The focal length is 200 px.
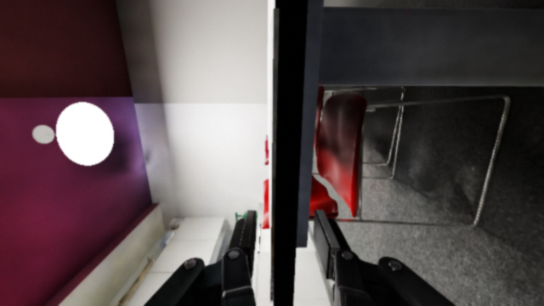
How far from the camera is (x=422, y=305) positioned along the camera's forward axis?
0.07m

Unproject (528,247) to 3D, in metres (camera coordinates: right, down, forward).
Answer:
(0.726, 0.269, 0.557)

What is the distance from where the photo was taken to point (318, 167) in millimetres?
1110

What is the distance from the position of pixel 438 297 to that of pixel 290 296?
0.22 metres

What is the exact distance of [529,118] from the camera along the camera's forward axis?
55.2 centimetres

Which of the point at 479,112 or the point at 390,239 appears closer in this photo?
the point at 479,112

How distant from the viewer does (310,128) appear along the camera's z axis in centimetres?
27.1

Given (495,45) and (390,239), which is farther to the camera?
(390,239)

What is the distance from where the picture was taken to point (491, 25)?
0.24m

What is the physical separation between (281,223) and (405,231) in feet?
3.77

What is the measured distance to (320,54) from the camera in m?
0.24

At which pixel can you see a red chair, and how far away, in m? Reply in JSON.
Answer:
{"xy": [342, 171], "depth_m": 0.848}

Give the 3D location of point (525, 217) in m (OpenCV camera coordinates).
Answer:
(0.726, 0.184, 0.562)

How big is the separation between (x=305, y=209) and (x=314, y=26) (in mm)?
251

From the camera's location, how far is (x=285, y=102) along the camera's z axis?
0.591 feet

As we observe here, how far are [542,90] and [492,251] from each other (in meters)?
0.50

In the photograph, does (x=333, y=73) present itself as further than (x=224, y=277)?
Yes

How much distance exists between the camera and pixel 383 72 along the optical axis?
25.3 cm
